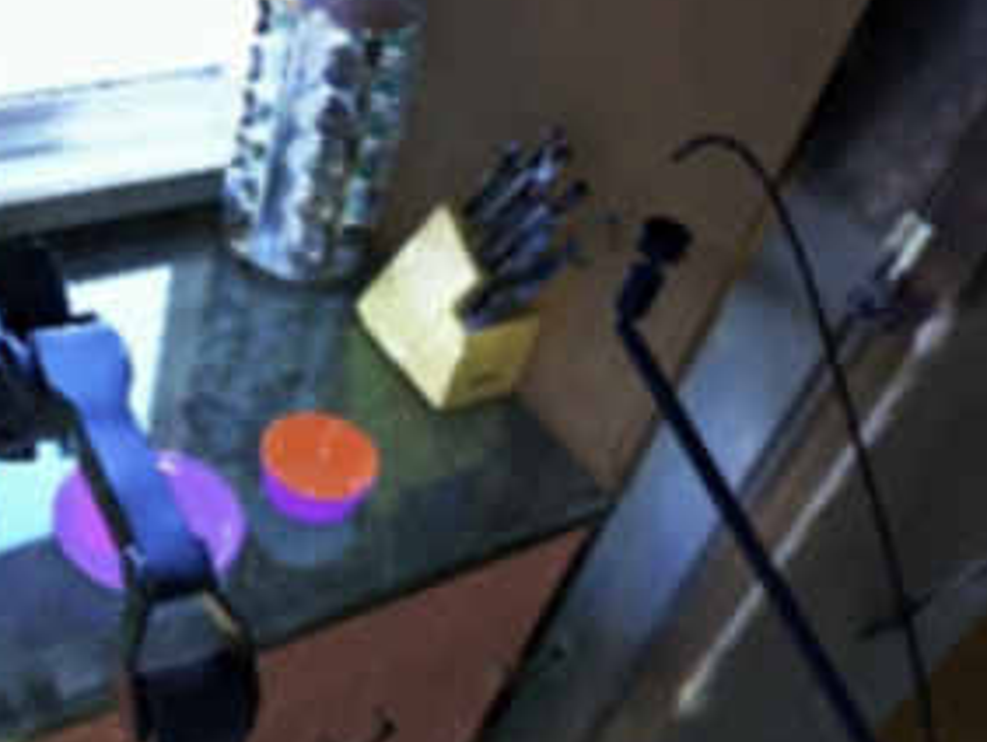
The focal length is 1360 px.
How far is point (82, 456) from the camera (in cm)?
88.8
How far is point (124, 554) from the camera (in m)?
0.831
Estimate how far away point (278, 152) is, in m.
1.541
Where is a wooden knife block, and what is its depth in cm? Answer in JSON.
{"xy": [488, 257], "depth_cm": 140.9}
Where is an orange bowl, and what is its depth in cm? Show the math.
Pixel: (288, 453)
Opposite edges: (263, 456), (377, 456)
Size in the image = 377 − 263 = 114 px
Physical size ≈ 11.7 cm
Distance from the camera = focal length × physical size / size in the image = 1360 × 11.7 / 114 = 139.6 cm
